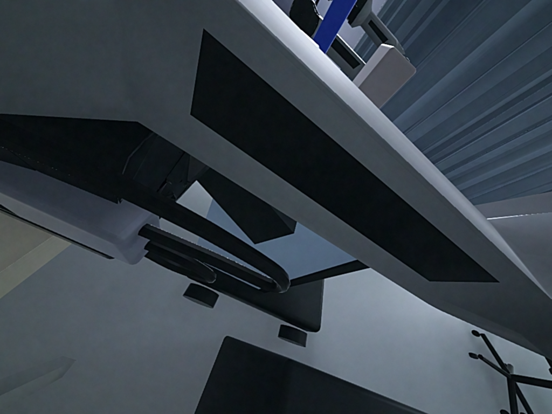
distant one of point (184, 222), point (231, 390):
point (231, 390)
point (256, 156) vs point (234, 212) closest:
point (256, 156)
measured depth of point (303, 298):
82.6 cm
depth reading for point (4, 384):
31.6 cm
3D distance between point (184, 222) and point (303, 298):
92.0 cm
